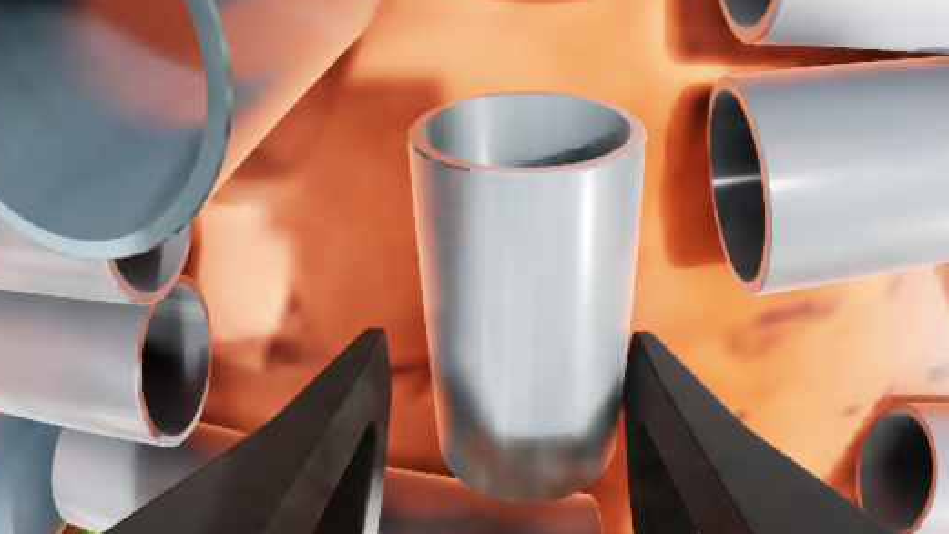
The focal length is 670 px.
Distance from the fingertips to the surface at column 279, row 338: 4.6 centimetres.
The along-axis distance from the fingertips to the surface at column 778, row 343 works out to 1.0 centimetres.
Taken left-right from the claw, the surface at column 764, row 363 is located 5.1 centimetres to the right.
